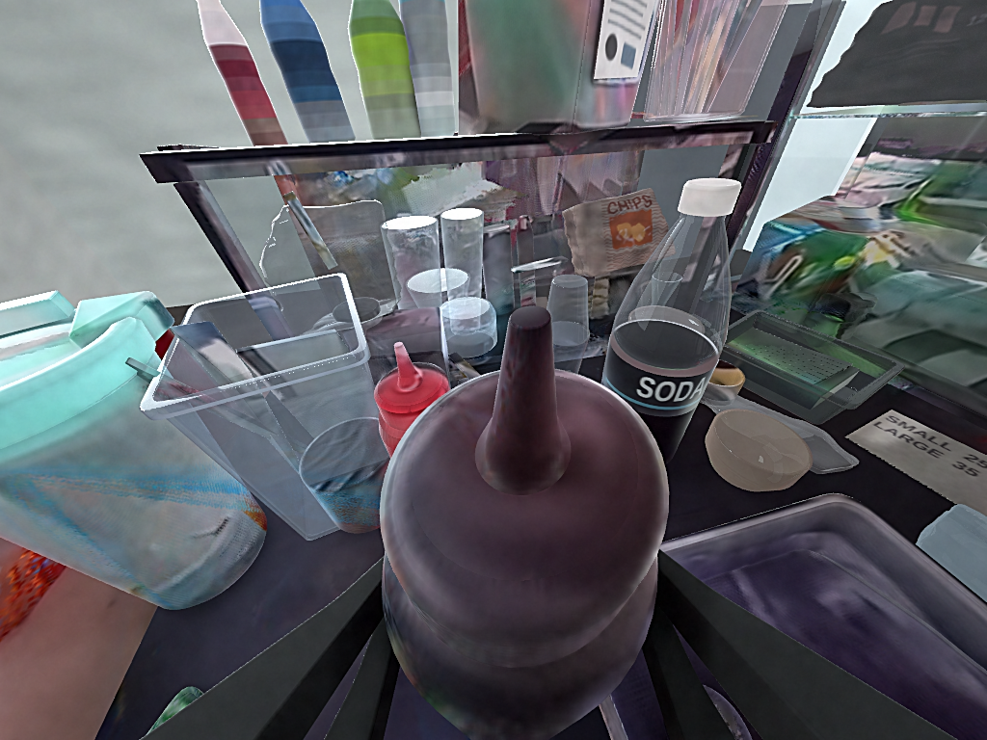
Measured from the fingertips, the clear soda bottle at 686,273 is 0.218 m away.
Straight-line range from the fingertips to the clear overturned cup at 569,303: 0.316 m.
